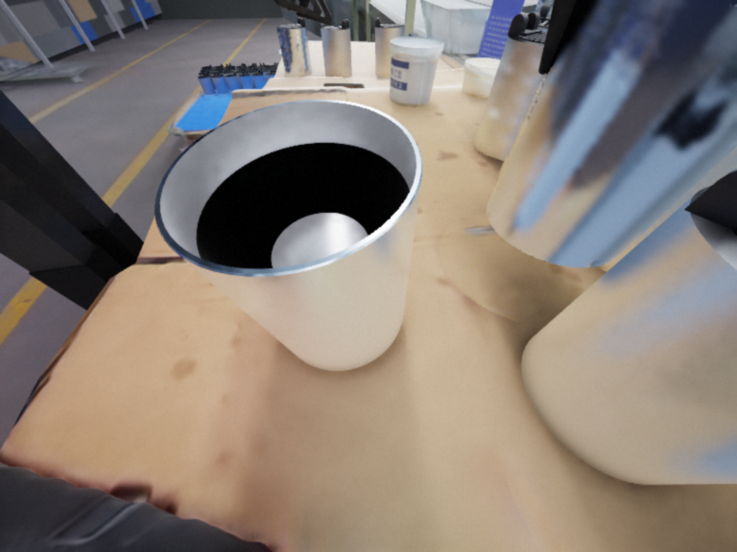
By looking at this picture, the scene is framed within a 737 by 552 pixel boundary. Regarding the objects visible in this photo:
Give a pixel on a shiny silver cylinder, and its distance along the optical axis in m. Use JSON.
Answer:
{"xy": [290, 45], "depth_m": 0.741}

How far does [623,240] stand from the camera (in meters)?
0.13

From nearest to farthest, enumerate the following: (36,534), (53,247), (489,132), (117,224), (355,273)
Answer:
(355,273), (36,534), (489,132), (53,247), (117,224)

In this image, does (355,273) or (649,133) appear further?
(649,133)

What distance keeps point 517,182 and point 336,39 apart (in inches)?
33.54

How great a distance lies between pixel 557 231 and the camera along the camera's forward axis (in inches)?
5.39

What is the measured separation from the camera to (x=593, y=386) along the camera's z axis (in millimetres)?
107

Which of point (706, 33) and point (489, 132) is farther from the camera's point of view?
point (489, 132)

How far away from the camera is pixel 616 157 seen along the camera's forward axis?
10.6 centimetres

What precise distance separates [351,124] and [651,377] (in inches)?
5.57

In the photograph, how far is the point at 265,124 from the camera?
106mm

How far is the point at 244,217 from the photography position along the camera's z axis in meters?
0.12

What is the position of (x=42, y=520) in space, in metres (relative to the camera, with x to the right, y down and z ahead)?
(-0.128, 0.096, 0.101)

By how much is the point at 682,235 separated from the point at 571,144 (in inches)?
2.26

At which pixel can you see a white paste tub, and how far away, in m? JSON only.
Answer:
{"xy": [407, 74], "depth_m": 0.407}

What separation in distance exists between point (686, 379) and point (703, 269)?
1.32 inches

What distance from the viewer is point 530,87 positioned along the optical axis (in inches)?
10.44

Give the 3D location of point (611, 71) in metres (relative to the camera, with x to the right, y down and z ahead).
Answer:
(0.089, -0.075, 0.094)

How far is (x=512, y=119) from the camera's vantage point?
29.0 cm
